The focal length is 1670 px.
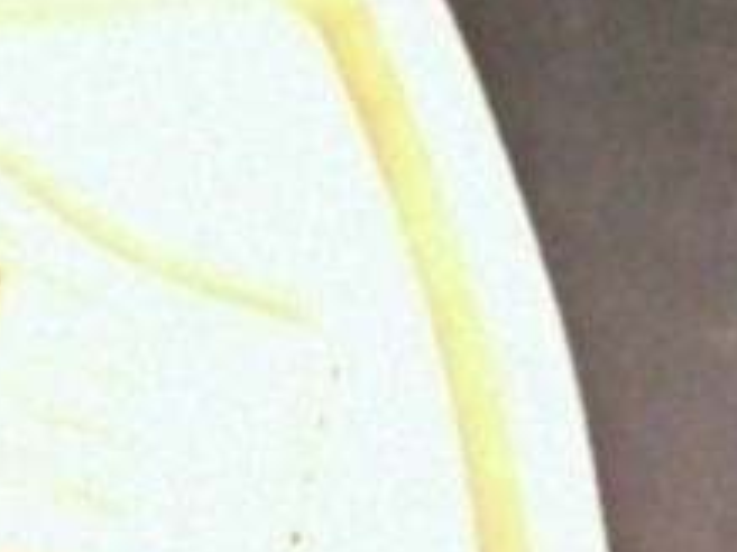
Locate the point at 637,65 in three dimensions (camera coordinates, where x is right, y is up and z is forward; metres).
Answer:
(0.043, 0.034, 0.271)

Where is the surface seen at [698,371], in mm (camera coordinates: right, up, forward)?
(50, -15, 259)

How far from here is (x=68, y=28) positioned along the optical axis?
0.24 m

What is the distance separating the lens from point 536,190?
26.0 centimetres

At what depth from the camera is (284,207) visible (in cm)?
24.4

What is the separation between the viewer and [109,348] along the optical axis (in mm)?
218

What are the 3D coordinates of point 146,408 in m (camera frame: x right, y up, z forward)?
(-0.029, -0.017, 0.217)

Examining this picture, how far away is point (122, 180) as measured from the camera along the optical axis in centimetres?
23.8

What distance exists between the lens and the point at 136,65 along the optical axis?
0.24m

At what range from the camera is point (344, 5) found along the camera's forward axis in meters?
0.25

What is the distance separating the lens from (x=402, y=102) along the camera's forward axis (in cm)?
24.5

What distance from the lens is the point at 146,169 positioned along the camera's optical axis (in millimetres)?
239
